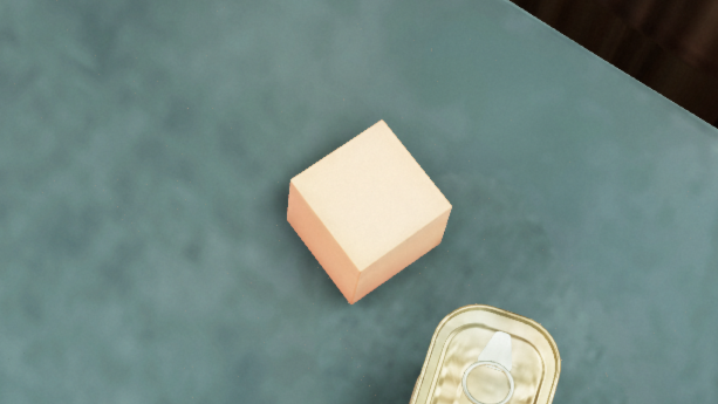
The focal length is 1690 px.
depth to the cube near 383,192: 728 millimeters
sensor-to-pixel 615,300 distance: 770 millimeters
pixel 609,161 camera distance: 792 millimeters
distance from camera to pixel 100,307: 755 millimeters
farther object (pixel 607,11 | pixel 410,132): pixel 607,11
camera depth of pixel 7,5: 800 millimeters
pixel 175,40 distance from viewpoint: 799 millimeters
